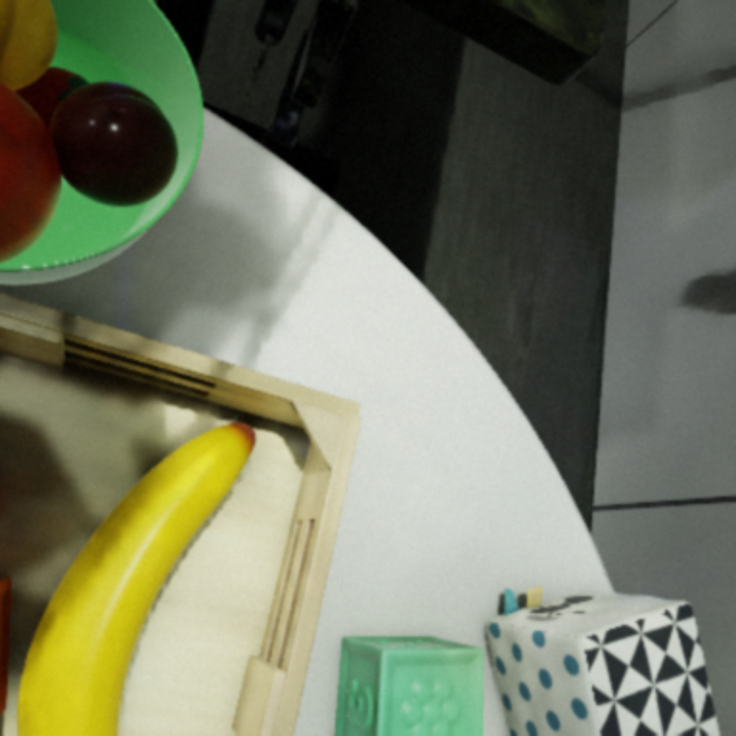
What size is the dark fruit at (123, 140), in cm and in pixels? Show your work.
Real size ≈ 4.9 cm
Endpoints: (57, 159), (172, 128)
Apparent size = sqrt((172 - 57)^2 + (159 - 128)^2) = 119 px
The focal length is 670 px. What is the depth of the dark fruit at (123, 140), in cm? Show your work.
Distance = focal length * real size / apparent size = 670 * 4.9 / 119 = 27.6 cm
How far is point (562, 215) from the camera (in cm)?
151.5
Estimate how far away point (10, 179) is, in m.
0.259
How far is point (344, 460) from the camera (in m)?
0.318
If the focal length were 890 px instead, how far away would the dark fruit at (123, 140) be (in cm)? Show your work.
Distance = focal length * real size / apparent size = 890 * 4.9 / 119 = 36.6 cm
